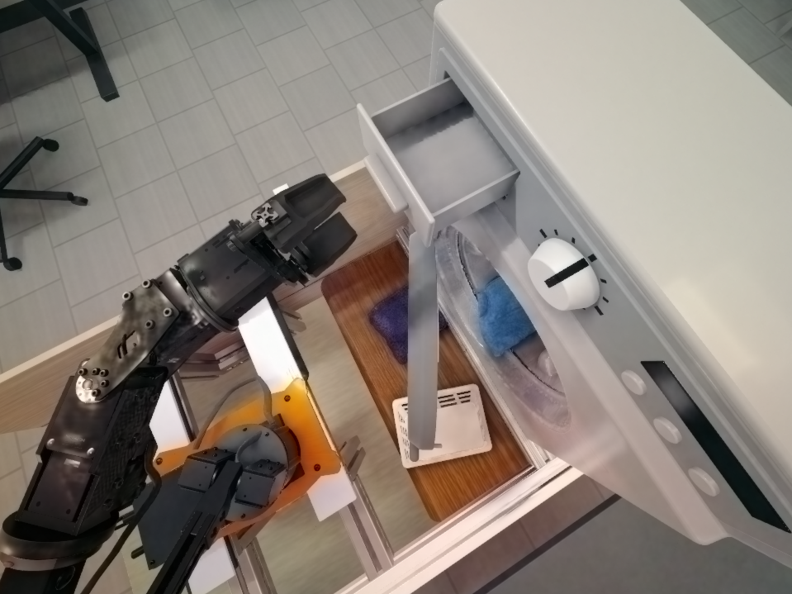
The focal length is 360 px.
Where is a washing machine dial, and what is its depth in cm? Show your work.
Pixel: (576, 283)
Endpoints: (541, 243), (583, 308)
Size in pixels = sqrt((583 - 541)^2 + (308 - 243)^2) = 77 px
Real size ≈ 4.7 cm
Depth = focal length * real size / size in pixels = 360 * 4.7 / 77 = 22.0 cm
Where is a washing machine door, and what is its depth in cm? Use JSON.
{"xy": [426, 397], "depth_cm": 31.4}
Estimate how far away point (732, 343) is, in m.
0.171
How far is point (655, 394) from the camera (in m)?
0.219
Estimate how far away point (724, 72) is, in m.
0.217
